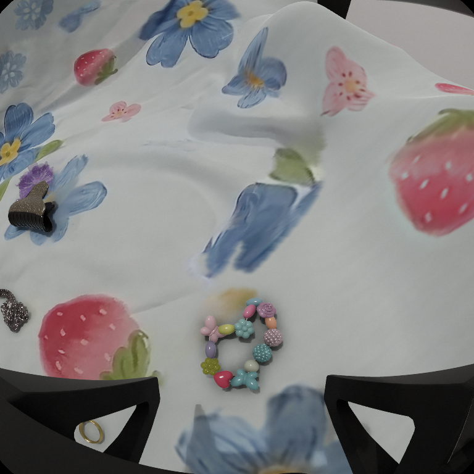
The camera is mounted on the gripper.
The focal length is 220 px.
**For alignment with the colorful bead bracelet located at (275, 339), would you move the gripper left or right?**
Right, I think.

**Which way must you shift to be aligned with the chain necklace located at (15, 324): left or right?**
I'm going with left.

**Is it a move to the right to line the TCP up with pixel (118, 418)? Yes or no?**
no

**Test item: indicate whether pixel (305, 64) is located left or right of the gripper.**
That's right.

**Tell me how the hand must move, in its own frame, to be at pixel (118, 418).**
You'd move 9.1 cm left, 5.8 cm down and 3.3 cm forward.

